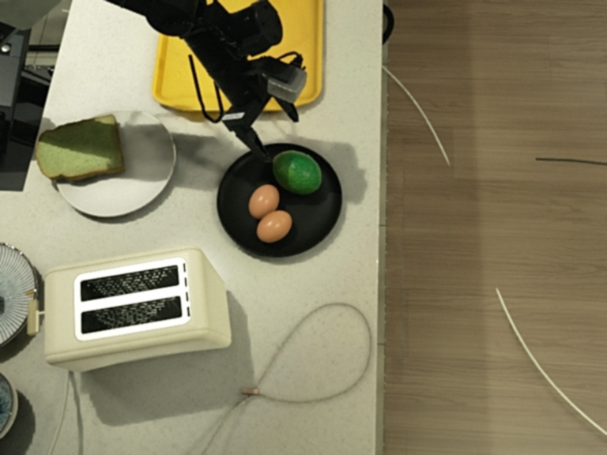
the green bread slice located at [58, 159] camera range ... 1013 mm
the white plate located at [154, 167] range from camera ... 1034 mm
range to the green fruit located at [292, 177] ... 952 mm
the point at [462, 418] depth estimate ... 1674 mm
